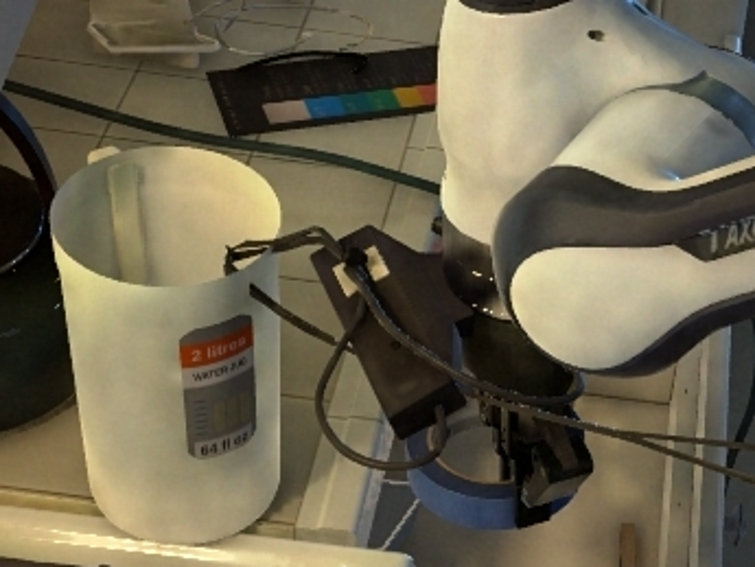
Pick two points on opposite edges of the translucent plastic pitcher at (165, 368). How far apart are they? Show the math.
True size ≈ 23.1 cm
Edge pixels: (165, 147), (165, 542)
Size in the image = 542 - 147 = 395 px
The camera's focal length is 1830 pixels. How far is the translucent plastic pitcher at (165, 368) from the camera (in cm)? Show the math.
Depth = focal length * true size / size in the image = 1830 * 23.1 / 395 = 107.0 cm
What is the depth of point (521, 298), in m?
0.784
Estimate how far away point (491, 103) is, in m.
0.842
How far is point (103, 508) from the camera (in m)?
1.090
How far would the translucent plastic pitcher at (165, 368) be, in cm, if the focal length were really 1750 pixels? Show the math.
Depth = focal length * true size / size in the image = 1750 * 23.1 / 395 = 102.3 cm
